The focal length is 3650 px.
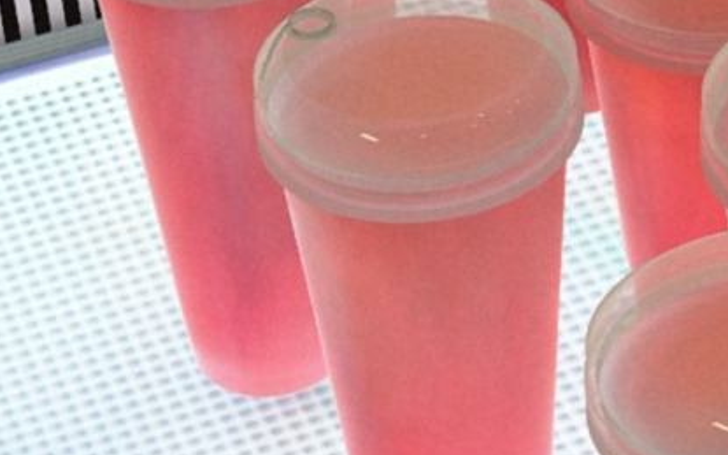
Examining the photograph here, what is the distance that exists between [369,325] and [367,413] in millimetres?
38

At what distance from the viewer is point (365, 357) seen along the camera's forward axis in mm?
1035

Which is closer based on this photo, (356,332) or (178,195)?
(356,332)

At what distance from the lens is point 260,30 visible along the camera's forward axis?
1.092 metres

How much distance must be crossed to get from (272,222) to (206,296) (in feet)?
0.139

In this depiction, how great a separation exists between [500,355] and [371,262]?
0.053 m

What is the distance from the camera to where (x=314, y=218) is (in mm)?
1008

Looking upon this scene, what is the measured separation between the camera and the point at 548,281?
103.3 centimetres

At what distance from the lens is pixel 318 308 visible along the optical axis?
3.418 ft

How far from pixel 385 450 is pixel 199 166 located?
12.4 centimetres

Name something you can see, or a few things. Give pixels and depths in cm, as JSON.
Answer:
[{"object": "pink cup", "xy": [353, 102], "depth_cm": 98.6}]

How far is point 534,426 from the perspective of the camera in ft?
3.486

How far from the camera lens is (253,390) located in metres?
1.197

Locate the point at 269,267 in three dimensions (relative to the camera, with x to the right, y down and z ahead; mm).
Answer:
(-30, 13, 1159)

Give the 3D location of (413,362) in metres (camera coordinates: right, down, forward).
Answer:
(0.014, 0.038, 1.029)

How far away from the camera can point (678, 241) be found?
1.083m
